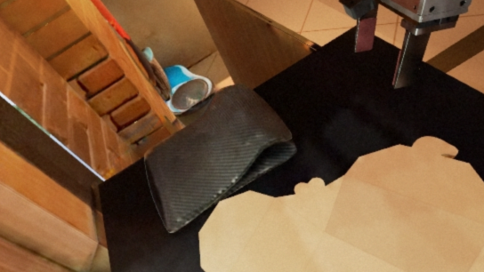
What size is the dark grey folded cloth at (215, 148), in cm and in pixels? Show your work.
Real span: about 23.2 cm
Opposite edges: (150, 190), (274, 111)
Apparent span = sqrt((274 - 150)^2 + (190 - 111)^2) = 147 px
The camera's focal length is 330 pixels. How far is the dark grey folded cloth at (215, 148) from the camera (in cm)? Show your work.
Depth = focal length * real span / apparent span = 330 * 23.2 / 147 = 52.1 cm
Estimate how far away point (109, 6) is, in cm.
205.3
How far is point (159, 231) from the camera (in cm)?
48.7
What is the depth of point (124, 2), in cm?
206.6
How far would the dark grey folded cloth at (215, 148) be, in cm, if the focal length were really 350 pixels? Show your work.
Depth = focal length * real span / apparent span = 350 * 23.2 / 147 = 55.2 cm
